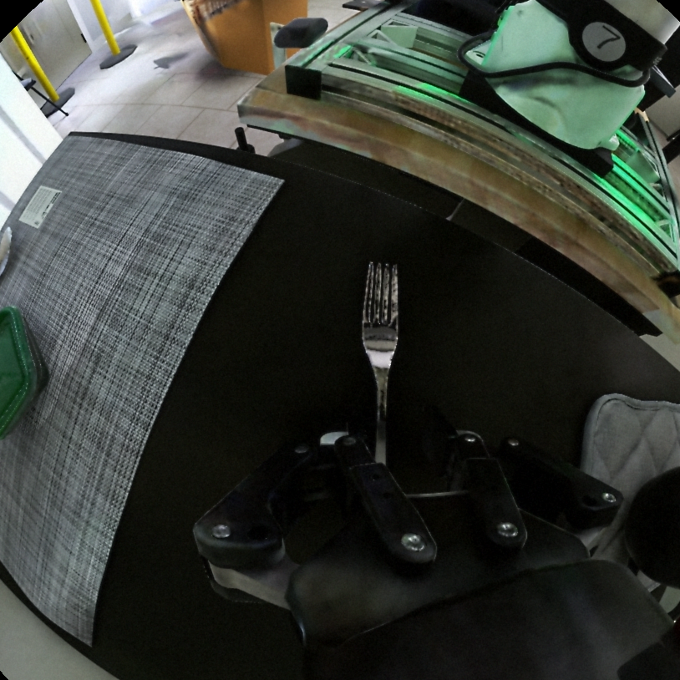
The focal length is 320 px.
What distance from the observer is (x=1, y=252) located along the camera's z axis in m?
0.203

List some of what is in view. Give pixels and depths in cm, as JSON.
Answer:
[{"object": "black mug", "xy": [677, 507], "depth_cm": 11.5}, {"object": "silver spoon", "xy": [2, 253], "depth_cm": 20.5}, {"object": "silver fork", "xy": [378, 355], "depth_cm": 19.9}]

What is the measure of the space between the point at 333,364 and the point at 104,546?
8.70 inches

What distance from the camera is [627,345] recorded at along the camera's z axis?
21.5cm

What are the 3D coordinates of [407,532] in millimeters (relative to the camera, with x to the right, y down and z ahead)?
(16, 45, 66)

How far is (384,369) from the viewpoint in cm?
19.4

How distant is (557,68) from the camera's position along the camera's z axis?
0.503ft

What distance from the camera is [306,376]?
0.198 m

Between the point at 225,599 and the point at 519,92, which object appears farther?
the point at 519,92

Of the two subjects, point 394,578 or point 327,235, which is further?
point 327,235

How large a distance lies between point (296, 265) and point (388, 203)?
86 millimetres

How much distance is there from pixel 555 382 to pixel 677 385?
0.203m

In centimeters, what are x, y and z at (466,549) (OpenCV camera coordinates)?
(3.2, 5.3, 6.5)

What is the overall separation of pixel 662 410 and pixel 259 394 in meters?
0.358

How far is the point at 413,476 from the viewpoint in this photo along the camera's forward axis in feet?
0.612

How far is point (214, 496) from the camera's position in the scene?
0.585ft

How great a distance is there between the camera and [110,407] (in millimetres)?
186

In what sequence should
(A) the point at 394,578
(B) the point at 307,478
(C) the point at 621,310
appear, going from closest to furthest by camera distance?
1. (A) the point at 394,578
2. (B) the point at 307,478
3. (C) the point at 621,310
